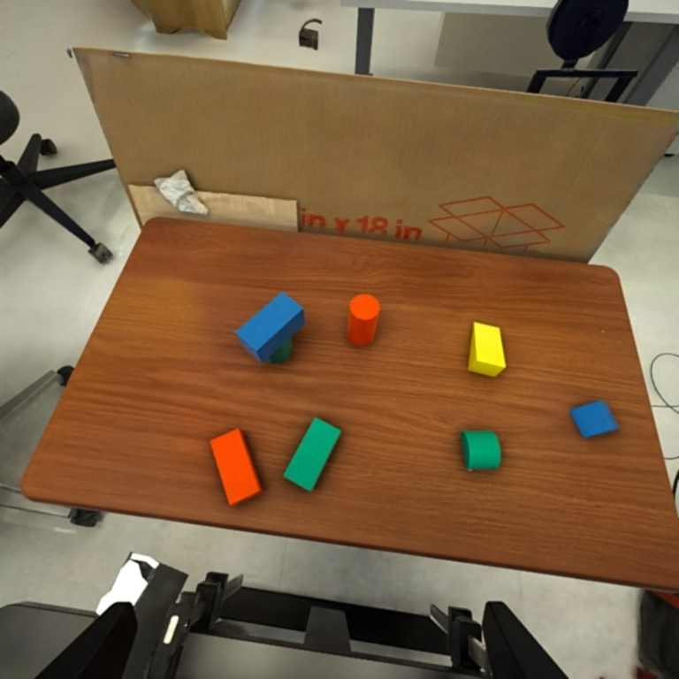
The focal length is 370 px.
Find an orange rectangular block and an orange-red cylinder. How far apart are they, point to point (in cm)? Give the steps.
Orange rectangular block: at (229, 453), depth ≈ 34.1 cm
Orange-red cylinder: at (363, 304), depth ≈ 36.2 cm
Difference in the image plane ≈ 18.5 cm
Depth difference = 36.2 - 34.1 = 2.1 cm
Straight-line distance = √(difference in the image plane² + depth difference²) = √(18.5² + 2.1²) = 18.6 cm
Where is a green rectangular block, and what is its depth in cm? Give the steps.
Pixel: (313, 457)
Opposite edges: (297, 484), (327, 423)
Span in pixels = √((327 - 297)² + (484 - 423)²) = 68 px
Real span ≈ 6.0 cm
Distance = focal length × real span / span in pixels = 370 × 6.0 / 68 = 32.6 cm
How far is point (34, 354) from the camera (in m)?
1.208
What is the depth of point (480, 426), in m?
0.372
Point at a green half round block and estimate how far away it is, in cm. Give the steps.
Pixel: (487, 448)
Opposite edges: (480, 430), (480, 469)
Span in pixels = 469 - 430 = 39 px
Real span ≈ 3.5 cm
Distance = focal length × real span / span in pixels = 370 × 3.5 / 39 = 33.2 cm
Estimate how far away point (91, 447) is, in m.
0.356
